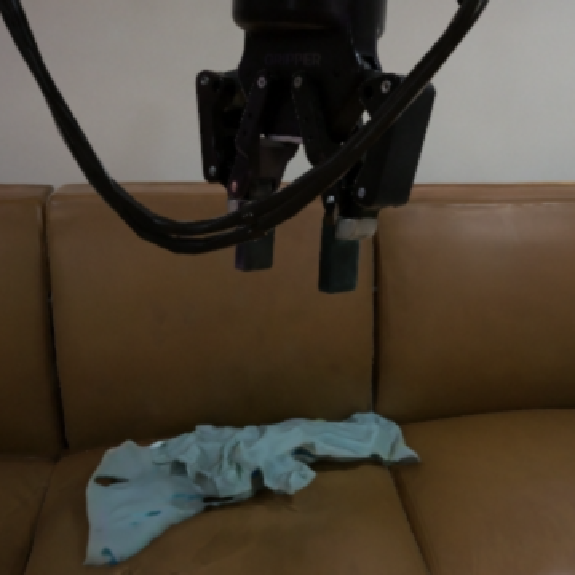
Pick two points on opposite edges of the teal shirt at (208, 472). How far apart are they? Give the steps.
Actual size ≈ 57.0 cm
Edge pixels: (87, 514), (379, 415)
Size in the image = √((379 - 87)² + (514 - 415)²) = 308 px
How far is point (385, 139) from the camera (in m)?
0.321
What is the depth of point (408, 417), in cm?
149.1
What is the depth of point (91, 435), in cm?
136.5
